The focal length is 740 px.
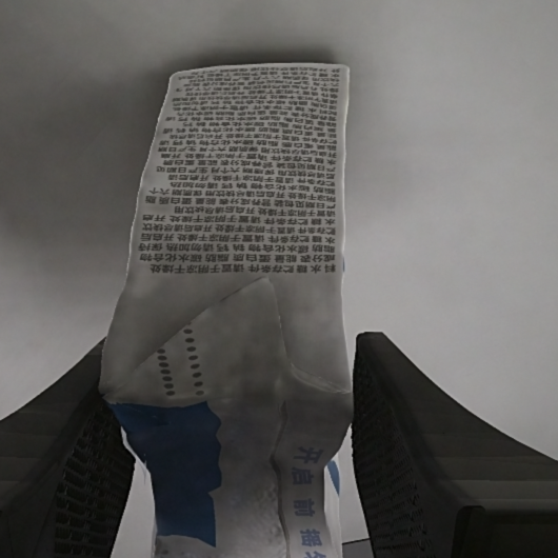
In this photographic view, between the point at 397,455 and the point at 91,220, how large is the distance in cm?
15.1

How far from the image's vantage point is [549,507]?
64 millimetres

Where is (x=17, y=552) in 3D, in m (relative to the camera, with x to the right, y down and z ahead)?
(-0.024, 0.025, 0.068)

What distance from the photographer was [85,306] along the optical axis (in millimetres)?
246

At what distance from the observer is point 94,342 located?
0.257 m

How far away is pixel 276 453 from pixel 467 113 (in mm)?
124

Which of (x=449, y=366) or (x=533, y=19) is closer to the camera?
(x=533, y=19)

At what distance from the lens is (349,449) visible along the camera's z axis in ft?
0.966

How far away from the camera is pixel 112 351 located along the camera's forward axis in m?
0.100

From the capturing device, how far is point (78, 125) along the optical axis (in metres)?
0.203

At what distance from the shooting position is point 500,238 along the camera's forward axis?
226mm

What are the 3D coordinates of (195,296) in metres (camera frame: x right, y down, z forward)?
(-0.012, 0.003, 0.109)

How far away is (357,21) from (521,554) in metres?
0.148

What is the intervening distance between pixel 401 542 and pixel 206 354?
35mm

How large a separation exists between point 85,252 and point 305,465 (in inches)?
5.50

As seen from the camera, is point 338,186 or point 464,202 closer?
point 338,186

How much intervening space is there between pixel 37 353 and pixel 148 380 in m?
0.178

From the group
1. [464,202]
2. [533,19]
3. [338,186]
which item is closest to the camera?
[338,186]

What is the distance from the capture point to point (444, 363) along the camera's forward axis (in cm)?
26.2

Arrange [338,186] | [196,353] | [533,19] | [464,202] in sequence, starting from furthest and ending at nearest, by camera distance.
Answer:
[464,202] > [533,19] > [338,186] > [196,353]

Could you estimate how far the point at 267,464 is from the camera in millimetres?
111

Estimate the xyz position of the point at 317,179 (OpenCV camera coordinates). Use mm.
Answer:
(7, -18, 135)

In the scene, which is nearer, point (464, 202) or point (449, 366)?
point (464, 202)
